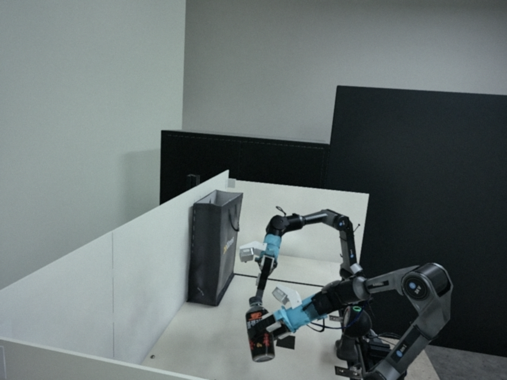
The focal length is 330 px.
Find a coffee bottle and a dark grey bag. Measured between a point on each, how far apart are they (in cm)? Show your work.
Coffee bottle: pixel (267, 349), depth ≈ 83.5 cm
Dark grey bag: pixel (203, 284), depth ≈ 126.9 cm
Difference across the image ≈ 23.4 cm
Depth difference = 126.9 − 83.5 = 43.4 cm
Distance = √(difference across the image² + depth difference²) = √(23.4² + 43.4²) = 49.3 cm
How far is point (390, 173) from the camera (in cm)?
222.9
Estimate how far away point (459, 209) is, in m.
2.199
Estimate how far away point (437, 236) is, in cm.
225.5
